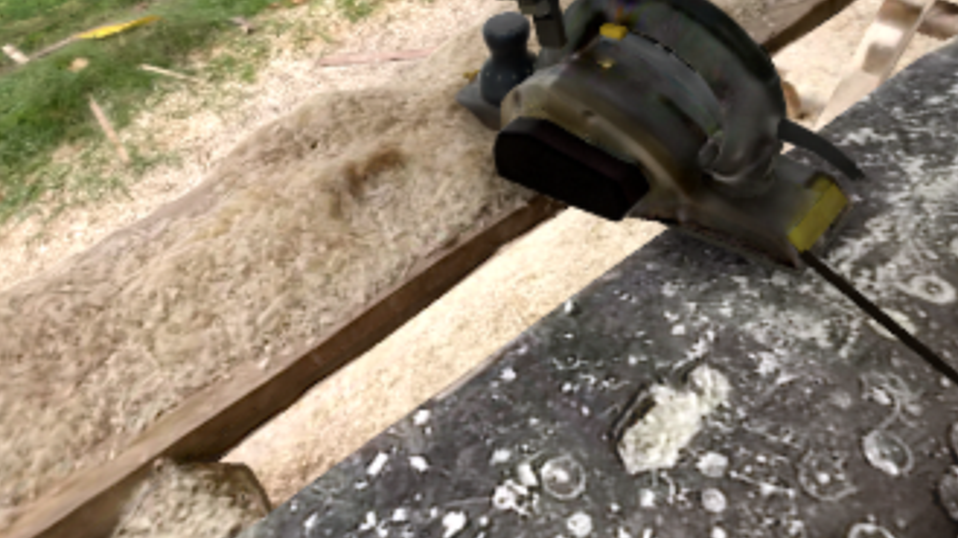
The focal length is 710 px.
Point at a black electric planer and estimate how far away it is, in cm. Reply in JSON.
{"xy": [604, 143], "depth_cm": 49.2}
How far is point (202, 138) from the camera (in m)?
2.187
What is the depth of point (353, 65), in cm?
238.2
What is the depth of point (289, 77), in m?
2.375
